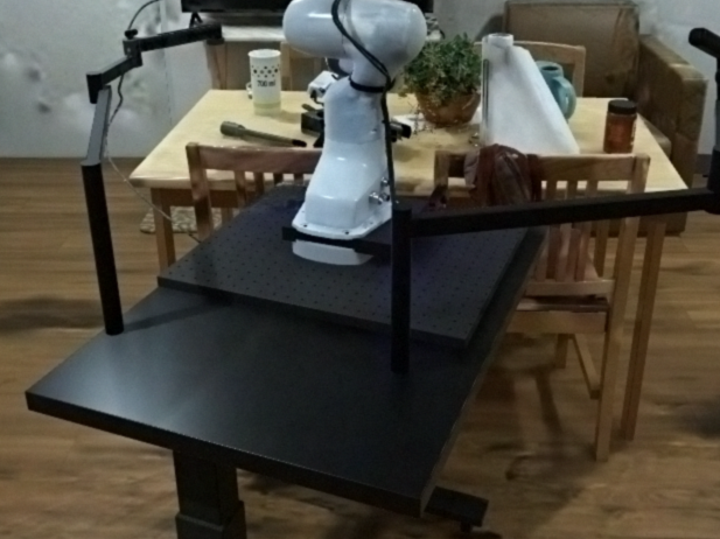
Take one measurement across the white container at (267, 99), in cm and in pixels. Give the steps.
True span ≈ 19.5 cm
Edges: (264, 49), (266, 116)
Span in the image = sqrt((266 - 264)^2 + (116 - 49)^2) = 67 px
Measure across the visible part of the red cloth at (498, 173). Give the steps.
True span ≈ 16.1 cm
Edges: (464, 177), (540, 170)
Span in the image = sqrt((540 - 464)^2 + (177 - 170)^2) = 76 px
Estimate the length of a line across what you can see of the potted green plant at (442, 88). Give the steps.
True span ≈ 22.7 cm
Edges: (434, 45), (449, 125)
Span in the image = sqrt((449 - 434)^2 + (125 - 45)^2) = 81 px
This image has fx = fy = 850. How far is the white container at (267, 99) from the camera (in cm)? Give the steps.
Distance = focal length * true span / span in the image = 850 * 19.5 / 67 = 247.4 cm
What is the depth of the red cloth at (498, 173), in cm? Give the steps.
Distance = focal length * true span / span in the image = 850 * 16.1 / 76 = 180.1 cm
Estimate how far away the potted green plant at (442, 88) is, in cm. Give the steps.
Distance = focal length * true span / span in the image = 850 * 22.7 / 81 = 238.2 cm
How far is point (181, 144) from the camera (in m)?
2.204
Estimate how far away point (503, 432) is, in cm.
227.8
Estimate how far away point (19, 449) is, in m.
2.213
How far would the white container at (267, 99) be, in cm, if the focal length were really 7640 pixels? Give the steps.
Distance = focal length * true span / span in the image = 7640 * 19.5 / 67 = 2223.6 cm
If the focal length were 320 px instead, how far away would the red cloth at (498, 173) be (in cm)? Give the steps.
Distance = focal length * true span / span in the image = 320 * 16.1 / 76 = 67.8 cm
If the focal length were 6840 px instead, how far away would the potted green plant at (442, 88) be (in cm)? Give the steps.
Distance = focal length * true span / span in the image = 6840 * 22.7 / 81 = 1916.9 cm
